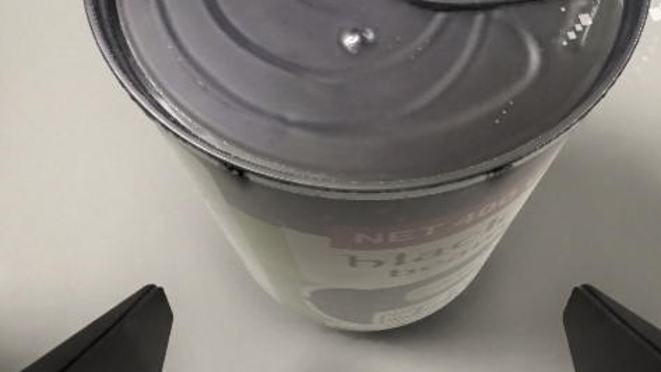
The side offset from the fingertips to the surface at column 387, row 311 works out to 0.4 centimeters right.
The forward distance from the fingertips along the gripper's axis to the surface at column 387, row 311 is 0.7 centimeters.
